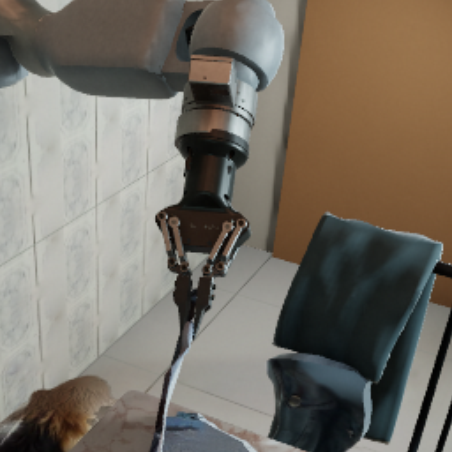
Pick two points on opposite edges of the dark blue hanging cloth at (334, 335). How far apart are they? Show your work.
True size ≈ 26.6 cm
Edges: (277, 320), (414, 358)
Size in the image = √((414 − 277)² + (358 − 320)²) = 142 px
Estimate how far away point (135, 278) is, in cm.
262.4
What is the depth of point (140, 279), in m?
2.668
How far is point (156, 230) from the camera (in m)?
2.667
